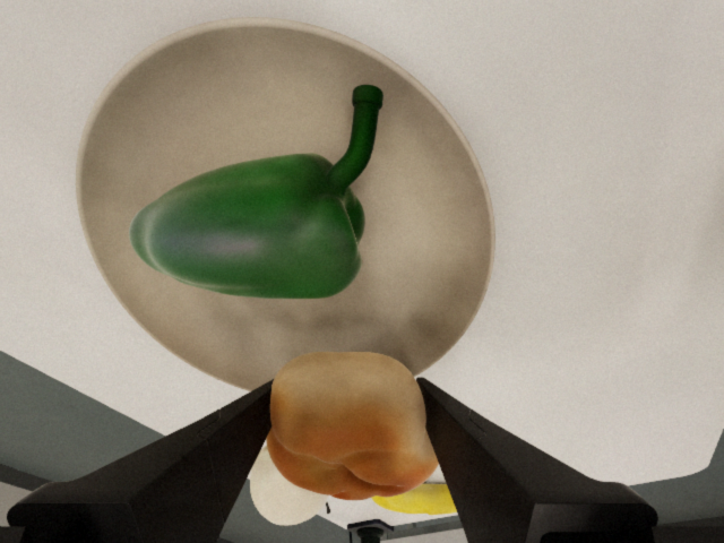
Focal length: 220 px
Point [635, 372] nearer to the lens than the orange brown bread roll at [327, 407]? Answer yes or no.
no
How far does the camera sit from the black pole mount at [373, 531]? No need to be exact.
41 centimeters
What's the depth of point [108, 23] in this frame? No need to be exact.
10 centimeters
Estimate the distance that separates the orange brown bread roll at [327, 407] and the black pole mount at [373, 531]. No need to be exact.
55 centimeters
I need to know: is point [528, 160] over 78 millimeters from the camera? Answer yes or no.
yes
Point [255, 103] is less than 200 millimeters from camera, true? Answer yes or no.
yes
